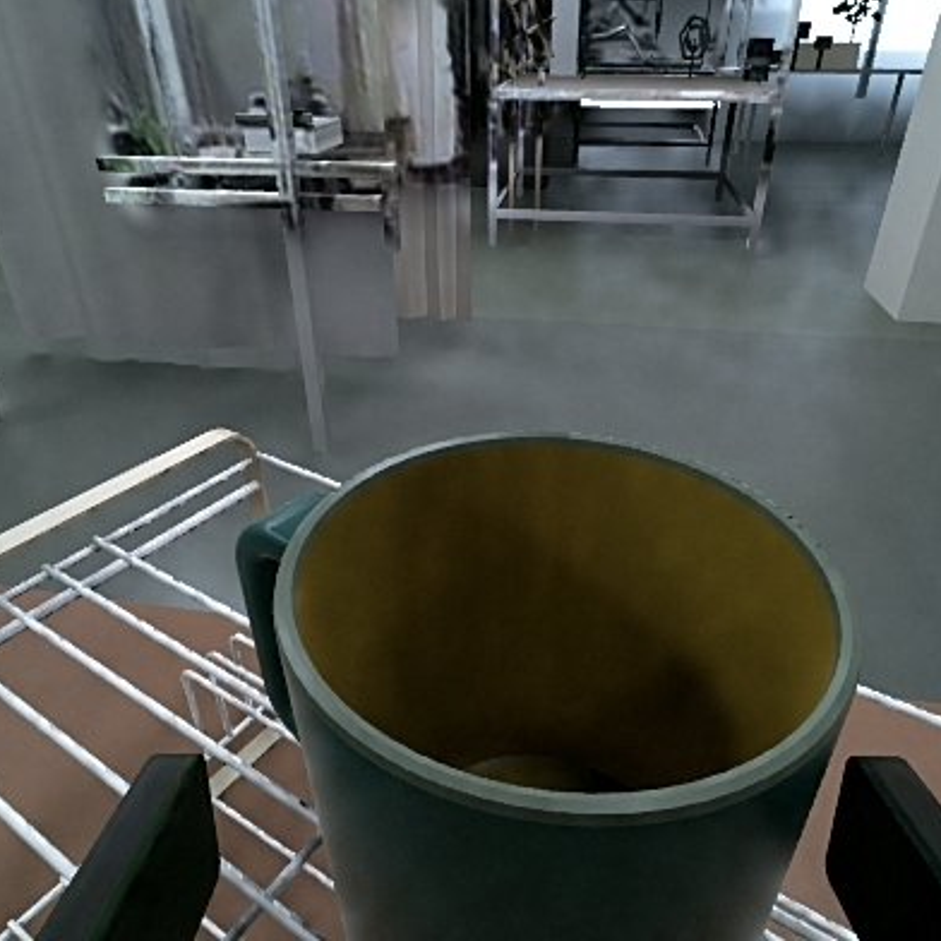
(1) The distance from the gripper fingertips to the teal mug is what? Tell me briefly.
Solution: About 5.5 cm from the teal mug.
(2) Ignoring left-right and up-down, how far ahead of the fingers along the gripper's pointing direction is pixel (x=493, y=625)? Tell me briefly.
Solution: About 4.4 cm along the axis.
(3) Is pixel (x=901, y=745) rightward of where the gripper currently is? Answer yes or no.
Solution: yes
(4) How far in front of the end effector tip, along its axis, is pixel (x=901, y=745)? Tell me briefly.
Solution: About 21.3 cm along the axis.
